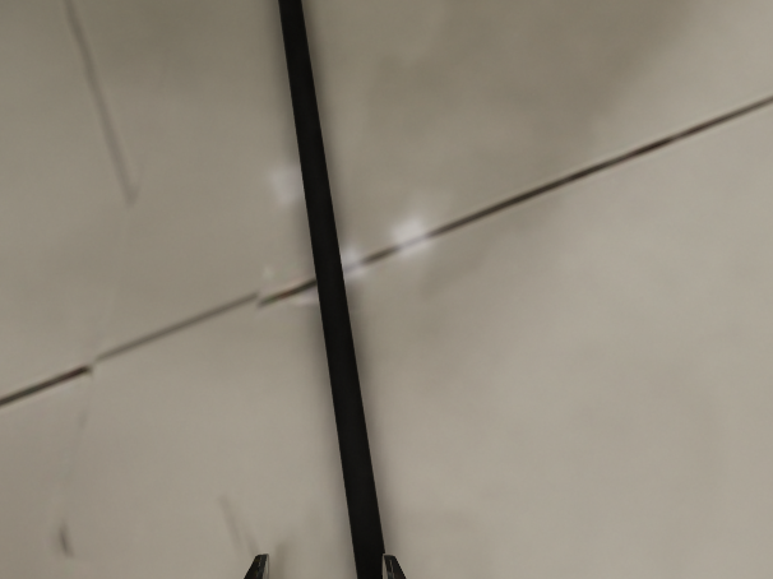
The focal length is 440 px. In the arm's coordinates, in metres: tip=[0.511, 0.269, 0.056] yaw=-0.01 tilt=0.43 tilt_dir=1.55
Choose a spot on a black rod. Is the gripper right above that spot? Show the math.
Black rod: pixel (350, 440)
Spot straight below the gripper: (327, 483)
Gap right in the image: about 0.008 m
Gap up in the image: about 0.016 m
Image right, in the arm's axes = (cos(yaw), sin(yaw)) = (cos(-0.01), sin(-0.01)) = (1.000, -0.010)
Image up, in the arm's axes = (-sin(yaw), cos(yaw)) = (0.010, 1.000)
Move = gap right * image right + gap up * image up = 0.008 * (1.000, -0.010) + 0.016 * (0.010, 1.000) = (0.008, 0.016) m
Goal = tip + move = (0.511, 0.269) + (0.008, 0.016) = (0.519, 0.285) m
Distance to move = sqrt(0.008^2 + 0.016^2) = 0.018 m
Lined up (within 0.02 m)? 0.018 < 0.02, so yes
